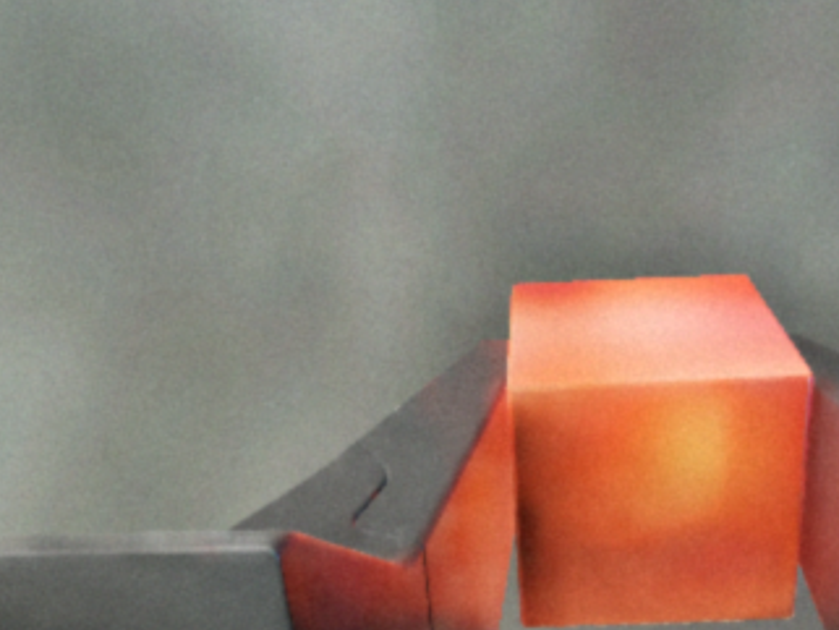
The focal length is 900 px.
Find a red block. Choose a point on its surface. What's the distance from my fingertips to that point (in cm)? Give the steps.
Where the fingertips would meet: at (619, 378), depth ≈ 11.2 cm
Red block: at (678, 424), depth ≈ 8.9 cm
Ahead = object depth - fingertip depth = 8.9 - 11.2 = -2.3 cm
Right of the fingertips ≈ 0.3 cm
Down from the fingertips ≈ 0.3 cm
Straight-line distance = sqrt(ahead^2 + right^2 + down^2) = sqrt((-2.3)^2 + 0.3^2 + 0.3^2) = 2.3 cm
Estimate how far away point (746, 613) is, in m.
0.098
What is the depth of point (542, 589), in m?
0.097
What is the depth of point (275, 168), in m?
0.131
